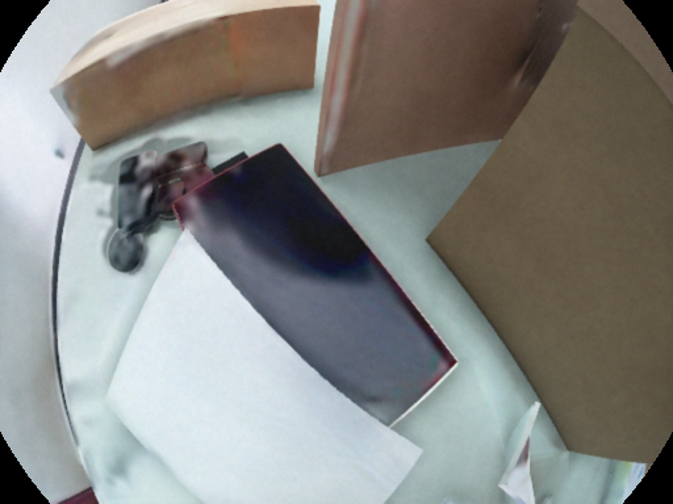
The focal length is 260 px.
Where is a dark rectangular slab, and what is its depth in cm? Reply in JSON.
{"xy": [324, 265], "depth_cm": 12.3}
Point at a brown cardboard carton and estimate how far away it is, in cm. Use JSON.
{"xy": [141, 49], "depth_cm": 9.6}
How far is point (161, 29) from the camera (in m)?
0.097
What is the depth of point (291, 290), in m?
0.117
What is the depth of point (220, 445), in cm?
8.4
